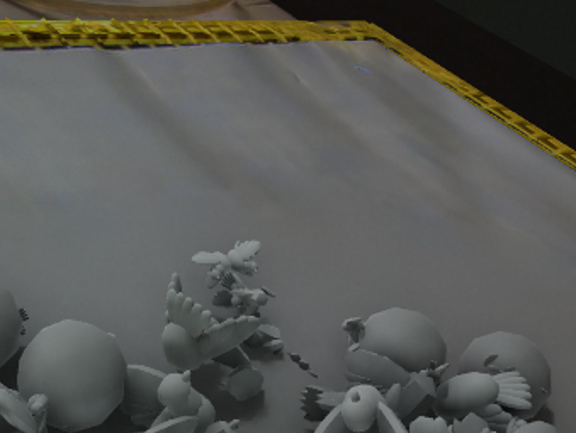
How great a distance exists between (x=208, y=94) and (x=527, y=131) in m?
0.178

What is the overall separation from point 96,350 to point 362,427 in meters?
0.071

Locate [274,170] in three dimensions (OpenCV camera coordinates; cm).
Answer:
(-0.6, -2.0, 38.6)

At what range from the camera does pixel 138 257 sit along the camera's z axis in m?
0.305

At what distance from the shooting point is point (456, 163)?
442 mm

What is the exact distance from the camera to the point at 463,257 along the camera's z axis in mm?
370

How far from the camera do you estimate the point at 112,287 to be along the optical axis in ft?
0.940

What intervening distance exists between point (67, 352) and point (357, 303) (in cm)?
13.0

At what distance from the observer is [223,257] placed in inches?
10.90

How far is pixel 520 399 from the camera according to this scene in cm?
27.2

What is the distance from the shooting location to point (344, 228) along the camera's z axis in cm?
36.5

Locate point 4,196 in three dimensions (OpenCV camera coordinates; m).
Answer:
(-0.101, -0.007, 0.308)

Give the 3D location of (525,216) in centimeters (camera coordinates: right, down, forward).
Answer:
(10.8, 0.0, 41.4)

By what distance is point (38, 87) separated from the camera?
1.237 ft

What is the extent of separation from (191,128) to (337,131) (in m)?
0.081

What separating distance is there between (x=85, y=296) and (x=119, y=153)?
3.65 inches

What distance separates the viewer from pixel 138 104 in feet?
1.297
